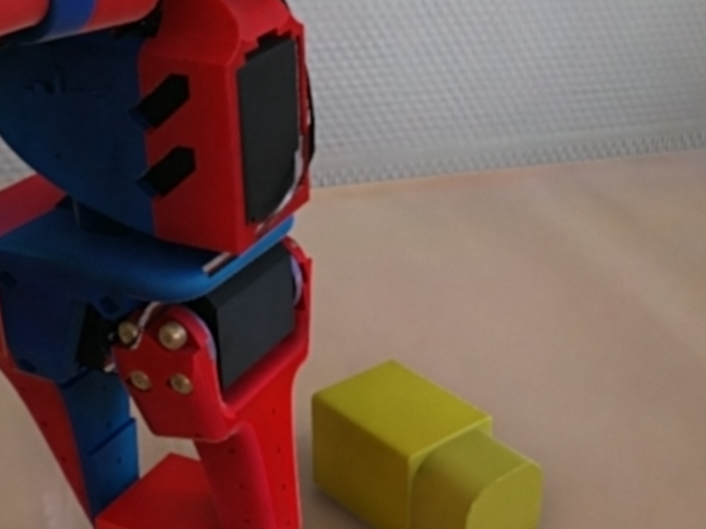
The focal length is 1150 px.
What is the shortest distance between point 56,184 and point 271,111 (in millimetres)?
46

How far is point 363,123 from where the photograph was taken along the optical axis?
0.598 m

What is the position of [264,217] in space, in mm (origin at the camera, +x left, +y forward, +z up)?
(17, 227, 9)

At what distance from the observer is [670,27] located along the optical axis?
62.9cm

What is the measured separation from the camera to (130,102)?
0.705 ft

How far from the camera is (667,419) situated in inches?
14.25

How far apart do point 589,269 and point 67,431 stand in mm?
253

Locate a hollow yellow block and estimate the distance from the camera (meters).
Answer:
(437, 496), 0.288 meters

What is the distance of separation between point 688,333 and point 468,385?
0.091 meters

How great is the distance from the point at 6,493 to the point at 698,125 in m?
0.470

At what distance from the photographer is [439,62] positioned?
0.596 m

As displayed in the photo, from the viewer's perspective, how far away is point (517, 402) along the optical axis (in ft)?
1.221

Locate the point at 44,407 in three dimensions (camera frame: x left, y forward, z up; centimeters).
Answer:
(7.1, 27.1, -3.3)

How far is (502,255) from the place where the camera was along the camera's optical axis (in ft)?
1.558

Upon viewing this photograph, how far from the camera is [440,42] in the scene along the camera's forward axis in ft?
1.943
